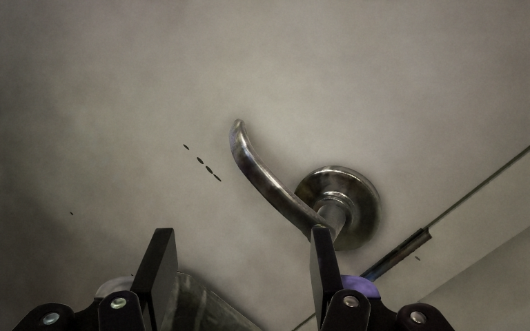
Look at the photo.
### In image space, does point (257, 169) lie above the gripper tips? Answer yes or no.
Yes.

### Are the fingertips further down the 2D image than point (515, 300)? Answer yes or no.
No.

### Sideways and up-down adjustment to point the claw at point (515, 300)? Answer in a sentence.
The move is 245 millimeters right and 177 millimeters down.

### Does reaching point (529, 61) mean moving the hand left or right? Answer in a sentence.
Pretty sure it's right.

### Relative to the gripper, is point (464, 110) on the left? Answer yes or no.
no

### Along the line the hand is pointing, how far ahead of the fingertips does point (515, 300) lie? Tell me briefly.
Around 149 millimeters to go.

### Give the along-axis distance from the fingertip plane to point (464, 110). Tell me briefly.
Approx. 187 millimeters.

